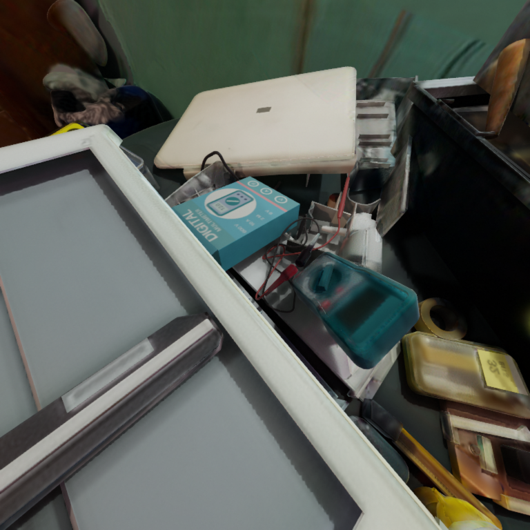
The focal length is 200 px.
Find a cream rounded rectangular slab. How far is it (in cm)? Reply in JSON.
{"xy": [278, 142], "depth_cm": 31.7}
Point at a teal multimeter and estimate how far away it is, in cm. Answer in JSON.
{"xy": [388, 310], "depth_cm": 14.5}
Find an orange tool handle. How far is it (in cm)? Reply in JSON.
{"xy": [506, 87], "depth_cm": 22.5}
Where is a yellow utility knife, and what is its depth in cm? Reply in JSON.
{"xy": [408, 443], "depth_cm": 19.1}
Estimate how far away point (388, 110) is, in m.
0.424
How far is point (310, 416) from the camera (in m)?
0.094
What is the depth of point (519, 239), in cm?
20.6
